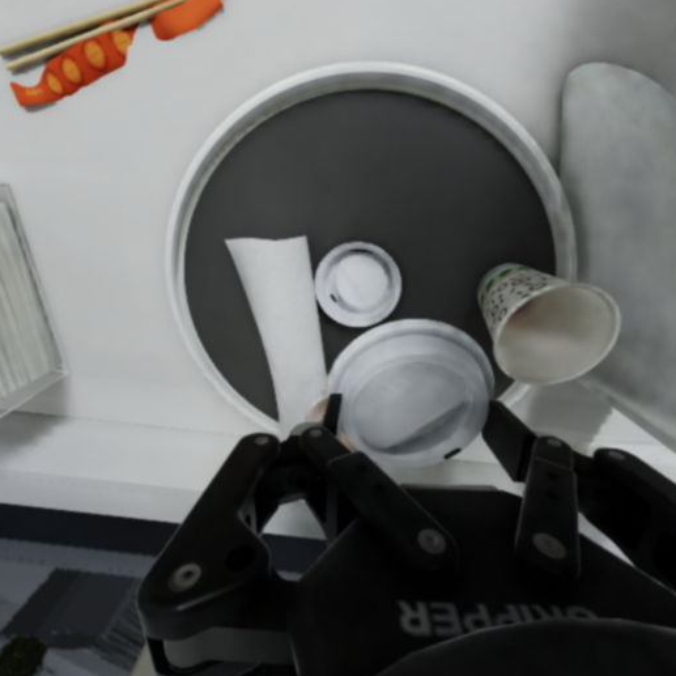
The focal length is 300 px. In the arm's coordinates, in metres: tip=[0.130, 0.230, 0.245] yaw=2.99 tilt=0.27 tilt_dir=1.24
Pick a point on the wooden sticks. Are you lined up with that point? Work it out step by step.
Wooden sticks: pixel (126, 11)
Going straight down, the gripper lands at: (396, 292)
Offset right in the image ≈ -0.245 m
Offset up in the image ≈ 0.217 m
Image right, in the arm's axes = (cos(yaw), sin(yaw)) = (cos(2.99), sin(2.99)) = (-0.989, 0.151)
Image up, in the arm's axes = (-sin(yaw), cos(yaw)) = (-0.151, -0.989)
Move = offset right × image right + offset up × image up = -0.245 × (-0.989, 0.151) + 0.217 × (-0.151, -0.989) = (0.210, -0.252) m
Goal = tip + move = (0.130, 0.230) + (0.210, -0.252) = (0.340, -0.022) m
Distance to move = √(0.210² + (-0.252)²) = 0.328 m
Lined up (within 0.02 m)? 0.328 ≥ 0.02, so no
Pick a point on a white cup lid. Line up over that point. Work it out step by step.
White cup lid: pixel (349, 290)
Going straight down, the gripper lands at: (396, 292)
Offset right in the image ≈ -0.051 m
Offset up in the image ≈ -0.004 m
Image right, in the arm's axes = (cos(yaw), sin(yaw)) = (cos(2.99), sin(2.99)) = (-0.989, 0.151)
Image up, in the arm's axes = (-sin(yaw), cos(yaw)) = (-0.151, -0.989)
Move = offset right × image right + offset up × image up = -0.051 × (-0.989, 0.151) + (-0.004) × (-0.151, -0.989) = (0.051, -0.004) m
Goal = tip + move = (0.130, 0.230) + (0.051, -0.004) = (0.181, 0.226) m
Distance to move = √(0.051² + (-0.004)²) = 0.051 m
Already lined up (within 0.02 m)? 0.051 ≥ 0.02, so no
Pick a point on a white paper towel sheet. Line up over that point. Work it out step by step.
White paper towel sheet: pixel (293, 311)
Going straight down, the gripper lands at: (396, 292)
Offset right in the image ≈ -0.105 m
Offset up in the image ≈ -0.016 m
Image right, in the arm's axes = (cos(yaw), sin(yaw)) = (cos(2.99), sin(2.99)) = (-0.989, 0.151)
Image up, in the arm's axes = (-sin(yaw), cos(yaw)) = (-0.151, -0.989)
Move = offset right × image right + offset up × image up = -0.105 × (-0.989, 0.151) + (-0.016) × (-0.151, -0.989) = (0.106, 0.000) m
Goal = tip + move = (0.130, 0.230) + (0.106, 0.000) = (0.236, 0.230) m
Distance to move = √(0.106² + 0.000²) = 0.106 m
Already lined up (within 0.02 m)? 0.106 ≥ 0.02, so no
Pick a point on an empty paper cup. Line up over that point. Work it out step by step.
Empty paper cup: pixel (528, 307)
Going straight down, the gripper lands at: (396, 292)
Offset right in the image ≈ 0.145 m
Offset up in the image ≈ -0.008 m
Image right, in the arm's axes = (cos(yaw), sin(yaw)) = (cos(2.99), sin(2.99)) = (-0.989, 0.151)
Image up, in the arm's axes = (-sin(yaw), cos(yaw)) = (-0.151, -0.989)
Move = offset right × image right + offset up × image up = 0.145 × (-0.989, 0.151) + (-0.008) × (-0.151, -0.989) = (-0.142, 0.030) m
Goal = tip + move = (0.130, 0.230) + (-0.142, 0.030) = (-0.012, 0.260) m
Distance to move = √((-0.142)² + 0.030²) = 0.145 m
Already lined up (within 0.02 m)? 0.145 ≥ 0.02, so no
